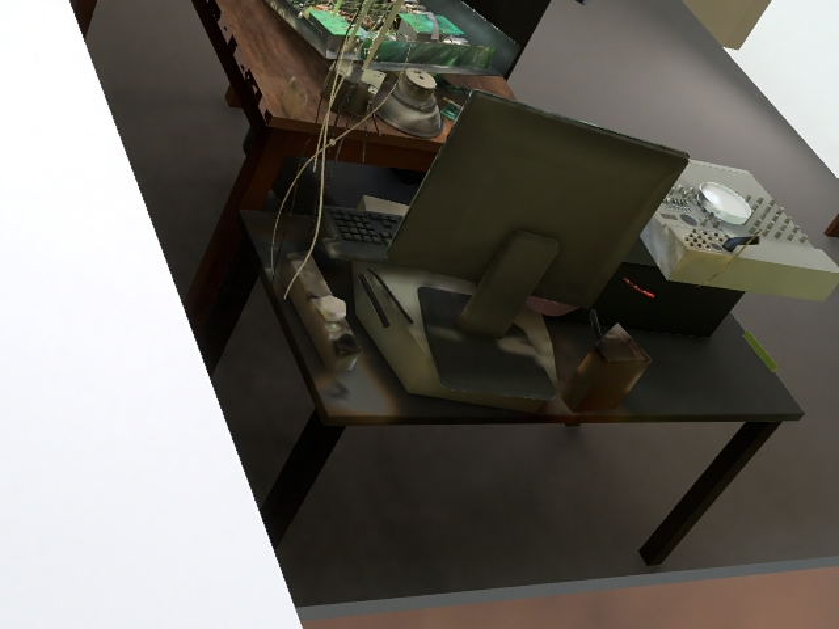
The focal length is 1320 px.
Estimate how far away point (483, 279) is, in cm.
225.4
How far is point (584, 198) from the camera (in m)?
2.18
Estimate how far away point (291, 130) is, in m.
2.41
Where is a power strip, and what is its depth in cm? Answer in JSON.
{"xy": [340, 350], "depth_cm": 219.3}
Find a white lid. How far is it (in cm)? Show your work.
Location: (737, 209)
Edge pixels: (698, 186), (747, 219)
Size in pixels = √((747 - 698)² + (219 - 186)²) = 59 px
Actual size ≈ 11.0 cm
Distance = focal length × actual size / size in pixels = 1320 × 11.0 / 59 = 246.1 cm
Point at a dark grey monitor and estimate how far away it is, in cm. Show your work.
Location: (501, 165)
Edge pixels: (440, 382), (583, 120)
Size in pixels = √((583 - 440)² + (382 - 120)²) = 298 px
Actual size ≈ 48.6 cm
Distance = focal length × actual size / size in pixels = 1320 × 48.6 / 298 = 215.3 cm
